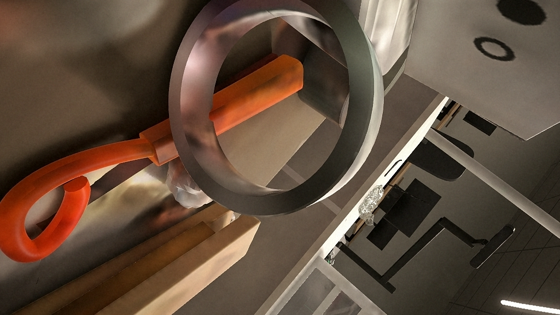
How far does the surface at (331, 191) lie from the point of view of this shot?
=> 5.2 inches
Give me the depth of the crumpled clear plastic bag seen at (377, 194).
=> 21.8 inches
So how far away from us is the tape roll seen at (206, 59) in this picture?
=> 6.5 inches
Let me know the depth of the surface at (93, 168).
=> 5.8 inches
